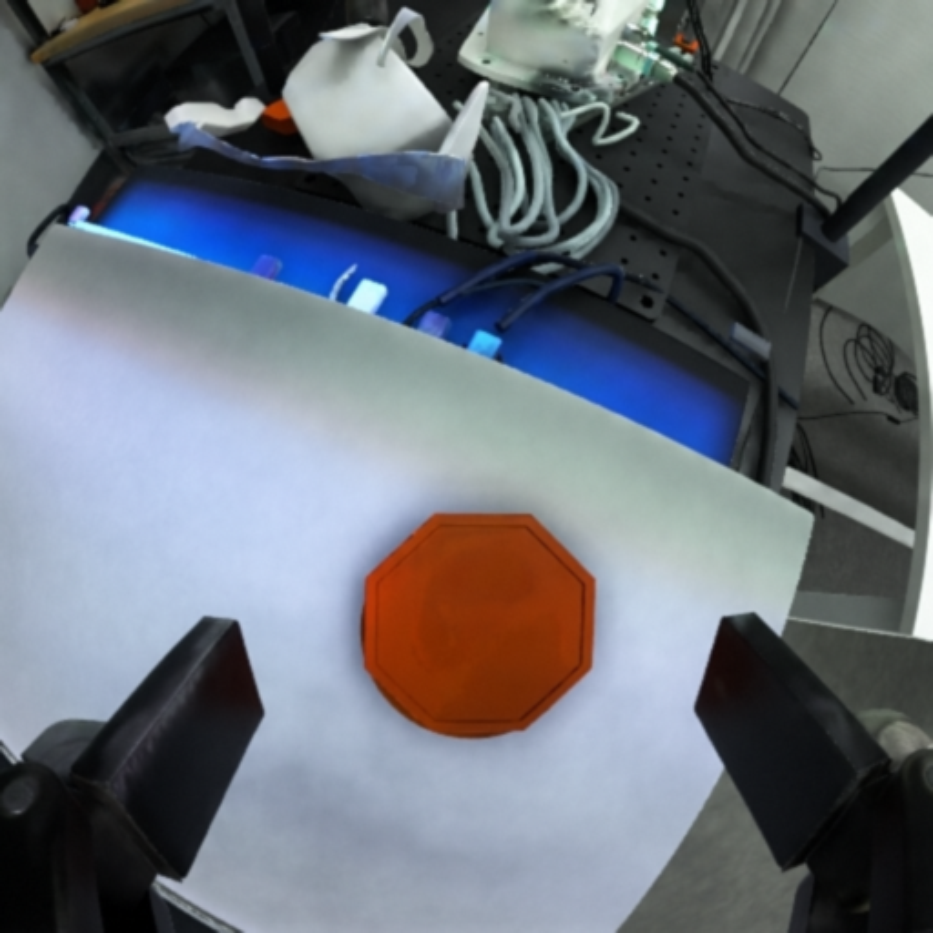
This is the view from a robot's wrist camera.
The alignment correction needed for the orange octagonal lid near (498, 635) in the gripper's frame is 0.6 centimetres right and 2.5 centimetres down.
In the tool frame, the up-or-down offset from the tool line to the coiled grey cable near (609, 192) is 17.4 centimetres up.
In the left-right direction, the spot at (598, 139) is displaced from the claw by 10.8 centimetres right.
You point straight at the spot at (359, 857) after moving 3.9 centimetres left and 10.8 centimetres down.
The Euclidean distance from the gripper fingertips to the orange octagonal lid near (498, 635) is 4.7 centimetres.
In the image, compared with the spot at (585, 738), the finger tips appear higher.
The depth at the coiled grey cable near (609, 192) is 28.2 centimetres.
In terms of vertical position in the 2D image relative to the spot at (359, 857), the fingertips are further up.
